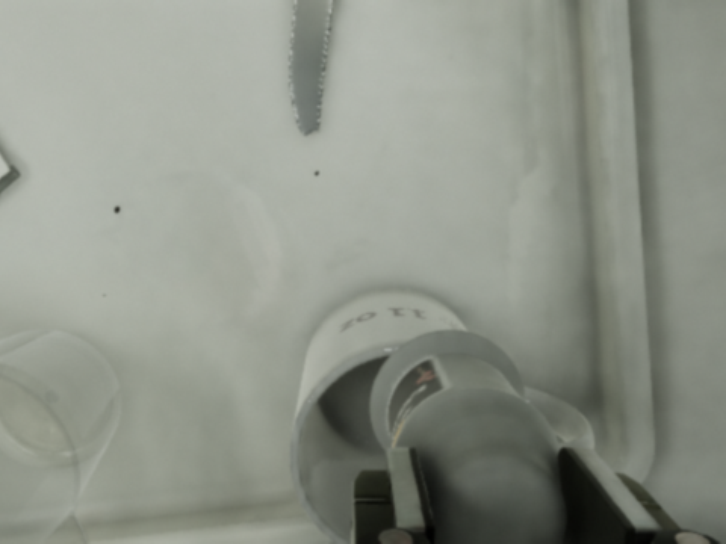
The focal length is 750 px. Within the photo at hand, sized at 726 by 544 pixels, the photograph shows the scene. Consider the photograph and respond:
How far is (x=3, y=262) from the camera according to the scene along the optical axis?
34.0cm

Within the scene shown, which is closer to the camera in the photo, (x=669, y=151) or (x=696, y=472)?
(x=669, y=151)

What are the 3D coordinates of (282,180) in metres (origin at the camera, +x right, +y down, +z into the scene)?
(-0.036, -0.041, 0.336)

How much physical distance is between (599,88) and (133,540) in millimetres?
284

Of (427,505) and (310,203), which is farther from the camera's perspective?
(310,203)

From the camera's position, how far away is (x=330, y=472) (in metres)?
0.302

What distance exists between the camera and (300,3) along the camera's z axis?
0.319 meters

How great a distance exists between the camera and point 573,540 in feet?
0.498

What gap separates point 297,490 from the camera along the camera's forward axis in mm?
260

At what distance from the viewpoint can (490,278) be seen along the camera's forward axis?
346mm

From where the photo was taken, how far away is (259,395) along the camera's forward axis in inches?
13.93

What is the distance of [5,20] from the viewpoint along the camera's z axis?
1.052 ft

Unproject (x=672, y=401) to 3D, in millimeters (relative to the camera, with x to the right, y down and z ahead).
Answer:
(149, 62, 365)

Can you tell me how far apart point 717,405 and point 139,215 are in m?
0.288

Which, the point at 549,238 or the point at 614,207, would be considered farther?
the point at 549,238

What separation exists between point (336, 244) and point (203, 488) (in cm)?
13.6

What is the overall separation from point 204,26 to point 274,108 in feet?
0.149
